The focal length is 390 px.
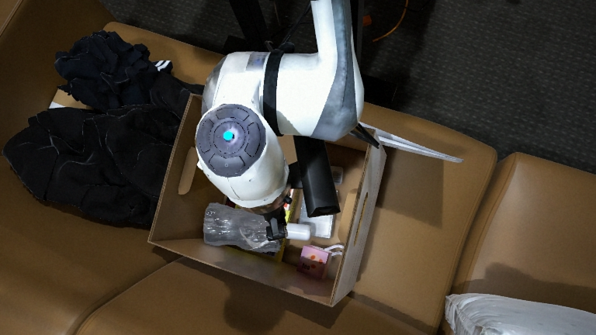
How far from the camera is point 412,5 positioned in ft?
5.250

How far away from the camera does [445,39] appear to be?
154.6 cm

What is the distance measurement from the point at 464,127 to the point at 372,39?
0.506 meters

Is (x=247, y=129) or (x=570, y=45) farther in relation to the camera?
(x=570, y=45)

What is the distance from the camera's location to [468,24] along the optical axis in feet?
5.088

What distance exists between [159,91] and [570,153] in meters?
1.376

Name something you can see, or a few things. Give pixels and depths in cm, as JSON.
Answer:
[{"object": "small pink box", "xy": [315, 262], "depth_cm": 87.5}, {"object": "white flat box", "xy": [412, 146], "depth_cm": 76.3}, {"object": "dark clothing", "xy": [95, 63], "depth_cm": 92.1}]

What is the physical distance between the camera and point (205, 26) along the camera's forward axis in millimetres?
1689

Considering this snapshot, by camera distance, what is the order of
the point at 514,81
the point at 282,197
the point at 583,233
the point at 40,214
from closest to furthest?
the point at 282,197, the point at 40,214, the point at 583,233, the point at 514,81

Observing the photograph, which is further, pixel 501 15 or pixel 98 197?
pixel 501 15

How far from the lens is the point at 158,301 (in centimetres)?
64.2

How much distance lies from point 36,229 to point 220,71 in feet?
1.829

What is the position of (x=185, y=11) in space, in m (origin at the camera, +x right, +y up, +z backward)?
(-0.493, 0.687, -1.720)

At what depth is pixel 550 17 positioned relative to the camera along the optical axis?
59.79 inches

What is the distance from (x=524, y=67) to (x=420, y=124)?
76.8 cm

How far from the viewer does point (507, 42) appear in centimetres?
151.4

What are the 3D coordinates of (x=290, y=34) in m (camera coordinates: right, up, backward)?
(-0.009, 0.162, -0.475)

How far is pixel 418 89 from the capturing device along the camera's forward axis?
4.946ft
